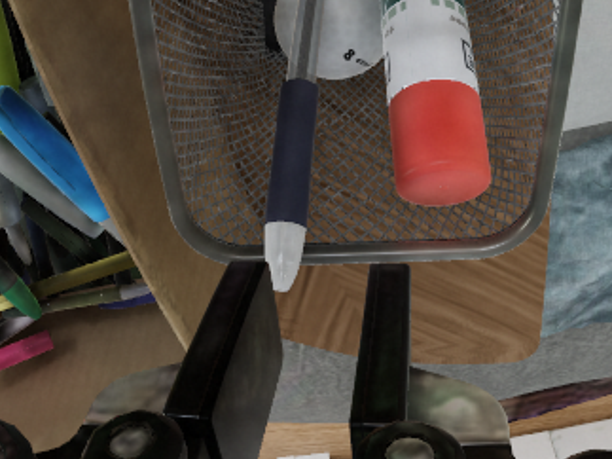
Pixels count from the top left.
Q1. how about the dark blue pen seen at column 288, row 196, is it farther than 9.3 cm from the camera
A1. yes

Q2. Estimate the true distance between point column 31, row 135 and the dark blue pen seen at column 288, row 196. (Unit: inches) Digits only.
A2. 3.4

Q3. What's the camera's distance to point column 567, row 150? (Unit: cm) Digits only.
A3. 83.5

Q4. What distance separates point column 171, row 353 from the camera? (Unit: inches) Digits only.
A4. 11.4

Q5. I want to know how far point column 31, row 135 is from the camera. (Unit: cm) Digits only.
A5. 19.2

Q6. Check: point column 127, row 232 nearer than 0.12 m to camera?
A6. no

